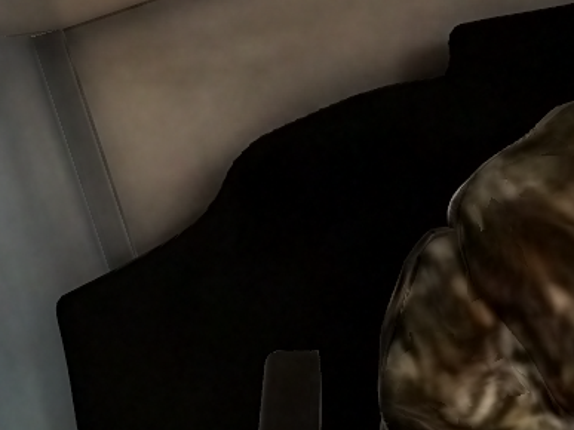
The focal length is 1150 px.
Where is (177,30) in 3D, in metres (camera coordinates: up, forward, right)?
(0.038, 0.238, -0.023)

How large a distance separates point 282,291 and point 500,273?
50 millimetres

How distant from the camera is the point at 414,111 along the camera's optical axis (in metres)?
0.222

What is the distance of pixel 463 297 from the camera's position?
0.182m

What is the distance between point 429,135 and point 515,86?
0.061 feet

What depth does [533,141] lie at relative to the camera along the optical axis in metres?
0.178

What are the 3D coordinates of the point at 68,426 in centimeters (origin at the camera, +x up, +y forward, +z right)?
(-3.8, 20.5, -3.9)

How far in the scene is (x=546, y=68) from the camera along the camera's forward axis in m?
0.214

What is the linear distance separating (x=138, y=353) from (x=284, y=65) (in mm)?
67

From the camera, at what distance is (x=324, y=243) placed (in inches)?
8.62

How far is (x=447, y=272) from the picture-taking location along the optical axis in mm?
185

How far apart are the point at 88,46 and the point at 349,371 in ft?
0.284

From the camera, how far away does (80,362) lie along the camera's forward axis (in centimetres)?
21.1

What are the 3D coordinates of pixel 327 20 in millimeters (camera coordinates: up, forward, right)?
(40, 236, 8)

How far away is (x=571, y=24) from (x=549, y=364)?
0.225 feet

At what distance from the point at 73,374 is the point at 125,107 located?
0.197ft

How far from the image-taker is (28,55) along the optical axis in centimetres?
23.3

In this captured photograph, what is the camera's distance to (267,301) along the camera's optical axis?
8.49 inches
